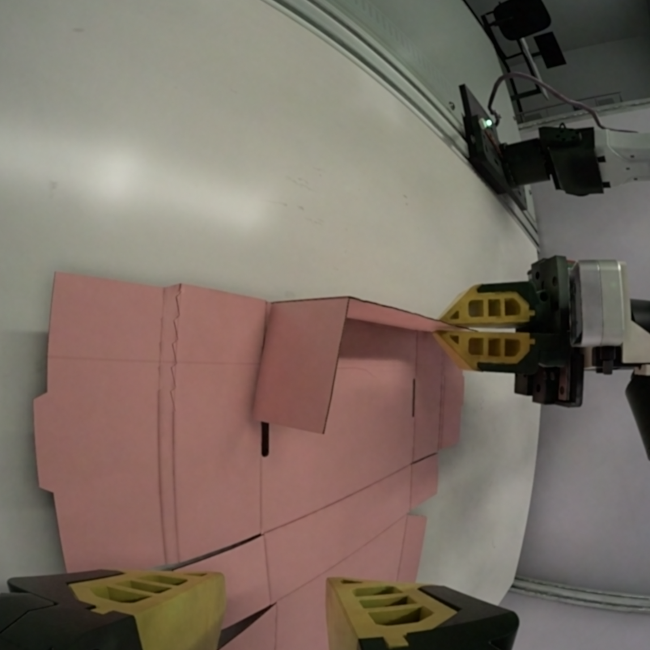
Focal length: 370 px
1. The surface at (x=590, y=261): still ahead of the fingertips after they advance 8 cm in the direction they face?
No.
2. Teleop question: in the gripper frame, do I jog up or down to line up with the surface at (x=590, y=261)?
up
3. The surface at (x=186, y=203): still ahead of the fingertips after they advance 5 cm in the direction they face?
No.
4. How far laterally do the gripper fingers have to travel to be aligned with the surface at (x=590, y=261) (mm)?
147 right
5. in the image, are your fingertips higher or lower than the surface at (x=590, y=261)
Lower.
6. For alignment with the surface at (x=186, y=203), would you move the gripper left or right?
left
